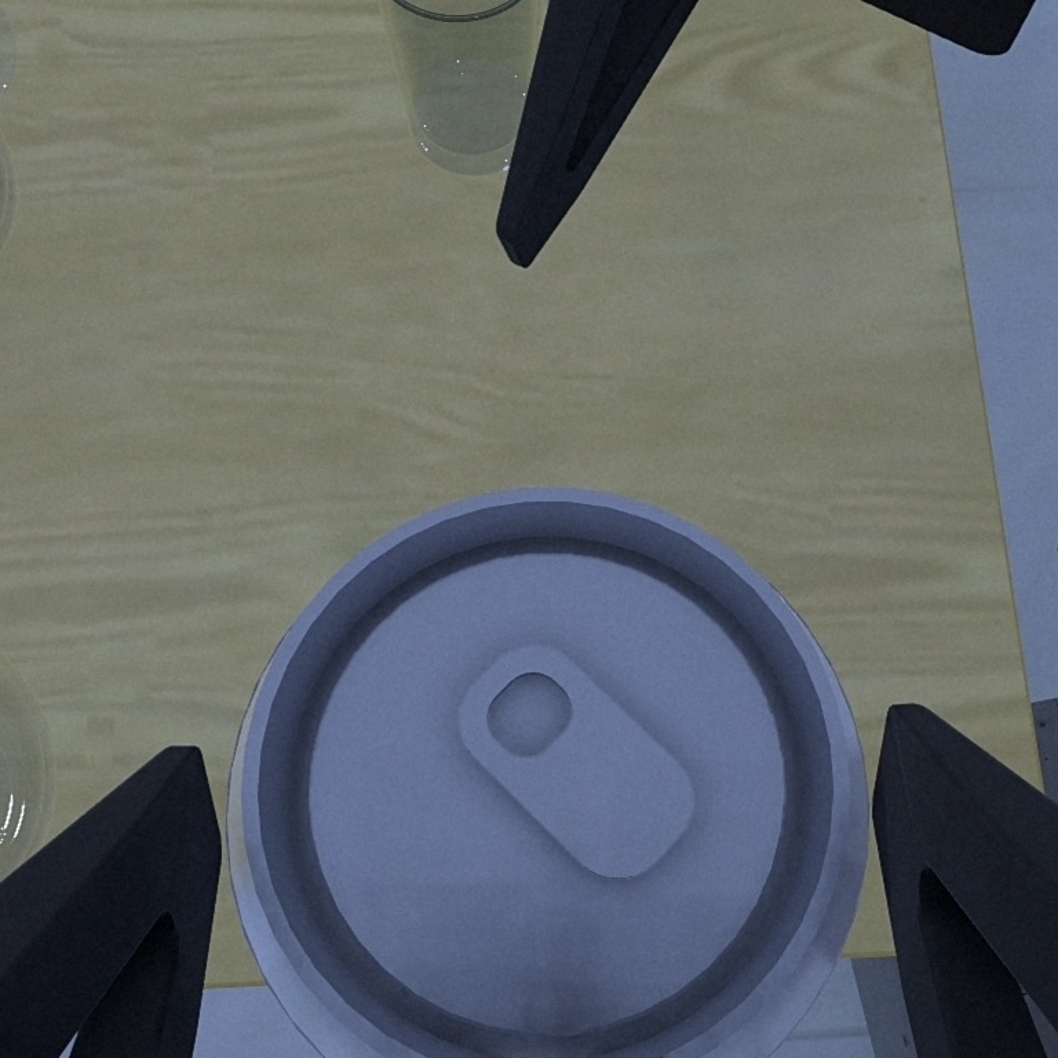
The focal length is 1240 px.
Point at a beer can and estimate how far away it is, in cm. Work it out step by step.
Position in the image: (576, 864)
Opposite edges: (230, 772), (866, 772)
Apparent size = 866 - 230 = 636 px
True size ~ 5.8 cm
Depth = focal length * true size / apparent size = 1240 * 5.8 / 636 = 11.3 cm
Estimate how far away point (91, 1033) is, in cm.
10.1
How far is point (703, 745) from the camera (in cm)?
11.9
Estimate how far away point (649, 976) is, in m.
0.112
